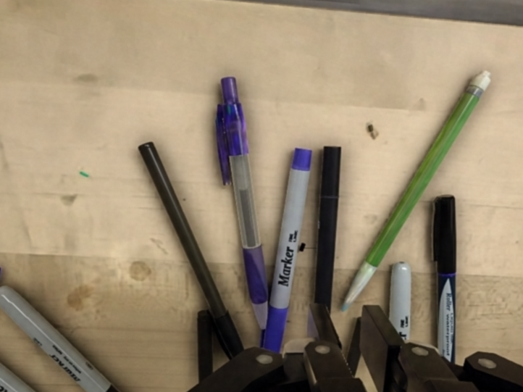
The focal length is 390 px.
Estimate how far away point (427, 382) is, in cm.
10.1
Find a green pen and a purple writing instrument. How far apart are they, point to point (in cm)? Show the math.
Green pen: pixel (470, 96), depth: about 20.3 cm
Purple writing instrument: pixel (234, 136), depth: about 20.0 cm
Gap in the image plane: about 12.3 cm
Depth gap = 20.3 - 20.0 = 0.3 cm
Total distance = sqrt(gap in the image plane^2 + depth gap^2) = sqrt(12.3^2 + 0.3^2) = 12.3 cm
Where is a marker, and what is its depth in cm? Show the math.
Location: (292, 202)
Edges: (278, 308), (303, 148)
Apparent span = sqrt((303 - 278)^2 + (308 - 148)^2) = 162 px
Real span: about 9.1 cm
Distance from the camera = focal length * real span / apparent span = 390 * 9.1 / 162 = 21.9 cm
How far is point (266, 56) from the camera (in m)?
0.200
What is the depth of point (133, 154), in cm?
21.1
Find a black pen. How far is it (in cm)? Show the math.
Location: (198, 262)
Edges: (144, 143), (220, 316)
Apparent span = sqrt((220 - 144)^2 + (316 - 143)^2) = 189 px
Real span: about 10.4 cm
Distance from the camera = focal length * real span / apparent span = 390 * 10.4 / 189 = 21.5 cm
